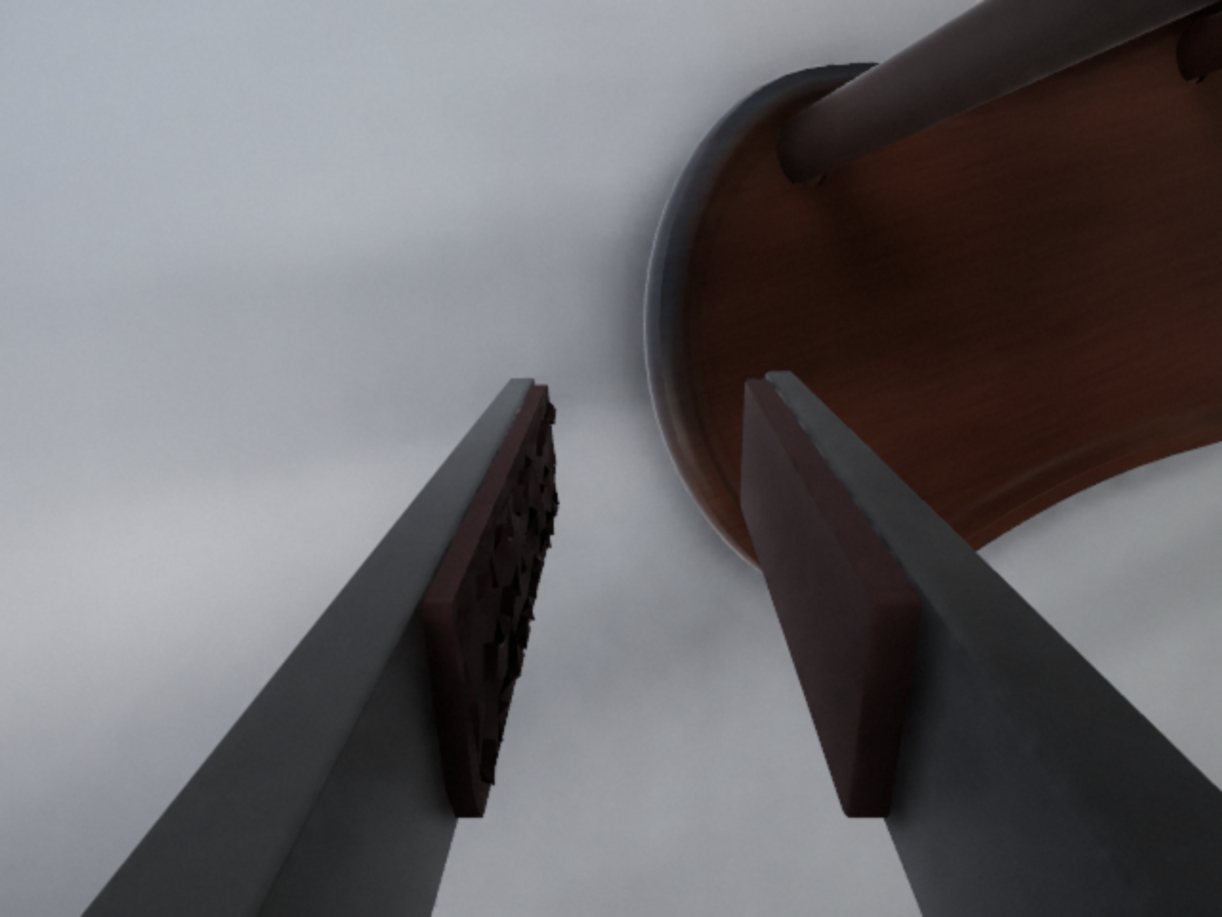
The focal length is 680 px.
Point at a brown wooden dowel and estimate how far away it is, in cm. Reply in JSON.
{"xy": [837, 127], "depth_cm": 14.0}
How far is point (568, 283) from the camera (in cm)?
16.3
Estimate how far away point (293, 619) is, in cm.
15.3
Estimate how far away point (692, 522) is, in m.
0.182
